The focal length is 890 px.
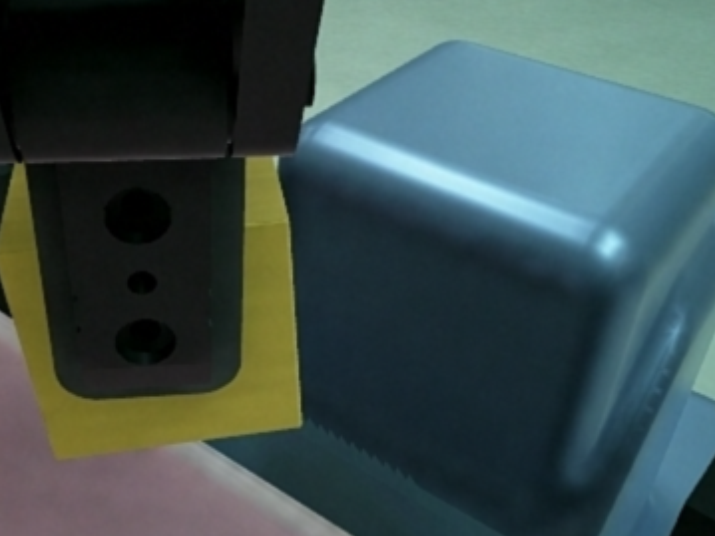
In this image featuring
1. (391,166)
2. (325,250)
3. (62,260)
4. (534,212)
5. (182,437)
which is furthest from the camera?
(325,250)

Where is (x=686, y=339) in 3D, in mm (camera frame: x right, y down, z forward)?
(181, 40, 513)

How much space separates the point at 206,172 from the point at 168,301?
0.016 metres

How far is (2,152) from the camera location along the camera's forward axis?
0.058m

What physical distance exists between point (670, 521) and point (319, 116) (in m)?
0.495

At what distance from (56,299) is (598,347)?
1.219 feet

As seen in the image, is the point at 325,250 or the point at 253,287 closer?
the point at 253,287

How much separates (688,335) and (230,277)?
461 mm

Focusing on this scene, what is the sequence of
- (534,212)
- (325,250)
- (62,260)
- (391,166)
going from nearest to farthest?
(62,260) → (534,212) → (391,166) → (325,250)

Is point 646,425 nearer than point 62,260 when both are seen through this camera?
No

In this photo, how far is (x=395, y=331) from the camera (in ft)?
1.616

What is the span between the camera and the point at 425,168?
0.455 metres

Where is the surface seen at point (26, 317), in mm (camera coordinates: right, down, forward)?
(-38, 6, 98)

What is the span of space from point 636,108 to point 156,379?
0.478m

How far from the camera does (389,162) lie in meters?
0.461

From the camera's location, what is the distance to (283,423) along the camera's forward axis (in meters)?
0.116

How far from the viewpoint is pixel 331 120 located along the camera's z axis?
48.7 centimetres

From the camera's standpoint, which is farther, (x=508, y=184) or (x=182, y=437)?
(x=508, y=184)

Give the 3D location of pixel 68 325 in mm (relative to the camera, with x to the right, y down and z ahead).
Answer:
(-33, 7, 98)

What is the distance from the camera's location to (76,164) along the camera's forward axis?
0.078m

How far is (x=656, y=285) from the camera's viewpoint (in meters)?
0.455

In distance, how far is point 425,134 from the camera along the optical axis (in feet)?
1.578

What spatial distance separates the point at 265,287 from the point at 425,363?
394mm
